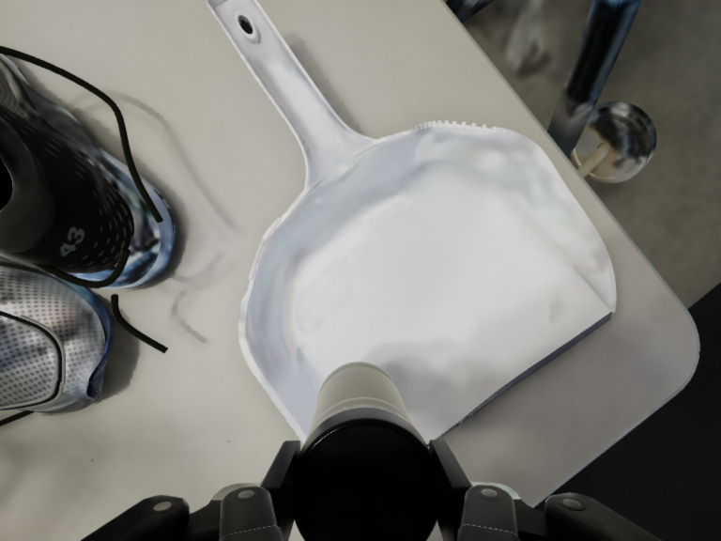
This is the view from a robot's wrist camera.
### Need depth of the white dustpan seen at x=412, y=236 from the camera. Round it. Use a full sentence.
The camera sees the white dustpan seen at x=412, y=236 at a depth of 30 centimeters.

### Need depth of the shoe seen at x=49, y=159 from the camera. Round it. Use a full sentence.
The camera sees the shoe seen at x=49, y=159 at a depth of 22 centimeters.

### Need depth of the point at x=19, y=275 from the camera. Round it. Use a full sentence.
The camera sees the point at x=19, y=275 at a depth of 27 centimeters.

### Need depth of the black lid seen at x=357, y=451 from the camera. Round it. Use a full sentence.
The camera sees the black lid seen at x=357, y=451 at a depth of 13 centimeters.

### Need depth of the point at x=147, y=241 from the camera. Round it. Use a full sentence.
The camera sees the point at x=147, y=241 at a depth of 27 centimeters.

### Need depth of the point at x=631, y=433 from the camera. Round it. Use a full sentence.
The camera sees the point at x=631, y=433 at a depth of 115 centimeters.

